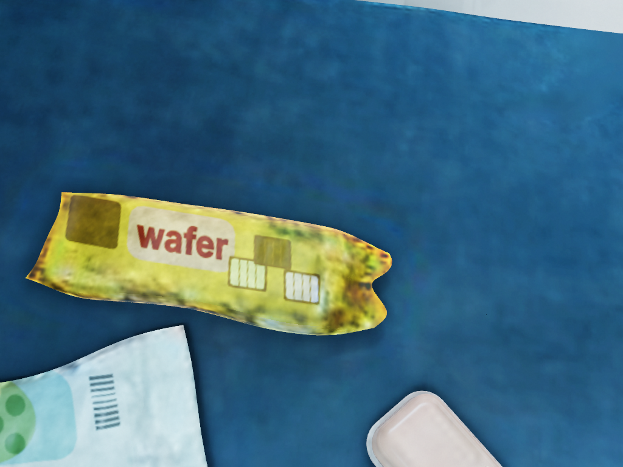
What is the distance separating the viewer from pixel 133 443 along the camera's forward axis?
0.353 m

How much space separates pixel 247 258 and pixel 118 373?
0.095m

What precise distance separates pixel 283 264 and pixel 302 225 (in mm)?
32

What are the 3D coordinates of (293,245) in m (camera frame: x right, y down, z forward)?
(-0.010, 0.007, 0.396)

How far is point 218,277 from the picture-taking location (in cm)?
38.6

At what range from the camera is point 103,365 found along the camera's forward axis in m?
0.375

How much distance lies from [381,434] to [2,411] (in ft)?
0.654

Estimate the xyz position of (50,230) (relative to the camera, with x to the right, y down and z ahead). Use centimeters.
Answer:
(-16.0, -0.2, 41.9)

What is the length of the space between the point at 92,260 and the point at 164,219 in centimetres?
4.8

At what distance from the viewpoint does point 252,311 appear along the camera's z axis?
0.380m

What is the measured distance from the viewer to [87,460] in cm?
34.1

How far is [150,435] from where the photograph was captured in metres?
0.361

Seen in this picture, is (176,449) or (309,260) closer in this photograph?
(176,449)

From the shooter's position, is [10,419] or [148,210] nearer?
[10,419]

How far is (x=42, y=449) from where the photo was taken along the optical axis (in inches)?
13.58

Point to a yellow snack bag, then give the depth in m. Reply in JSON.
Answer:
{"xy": [319, 286], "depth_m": 0.386}

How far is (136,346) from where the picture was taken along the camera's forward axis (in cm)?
38.7

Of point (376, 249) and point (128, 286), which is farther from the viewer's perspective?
point (376, 249)
